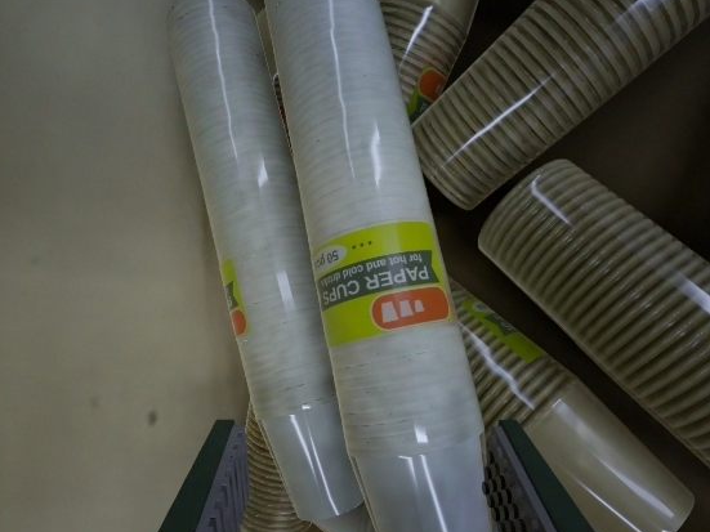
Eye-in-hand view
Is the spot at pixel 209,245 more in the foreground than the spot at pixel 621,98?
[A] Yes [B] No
[B] No
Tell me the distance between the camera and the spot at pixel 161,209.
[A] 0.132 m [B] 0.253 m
[B] 0.253 m
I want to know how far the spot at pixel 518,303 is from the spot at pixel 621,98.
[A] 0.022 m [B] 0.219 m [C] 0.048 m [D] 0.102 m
[D] 0.102 m
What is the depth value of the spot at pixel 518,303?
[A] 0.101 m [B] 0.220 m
[B] 0.220 m
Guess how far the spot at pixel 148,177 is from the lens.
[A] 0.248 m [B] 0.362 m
[A] 0.248 m
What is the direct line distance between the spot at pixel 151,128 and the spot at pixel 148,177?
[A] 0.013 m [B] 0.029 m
[B] 0.029 m
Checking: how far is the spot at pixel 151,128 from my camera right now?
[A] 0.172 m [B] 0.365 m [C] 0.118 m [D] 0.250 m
[D] 0.250 m
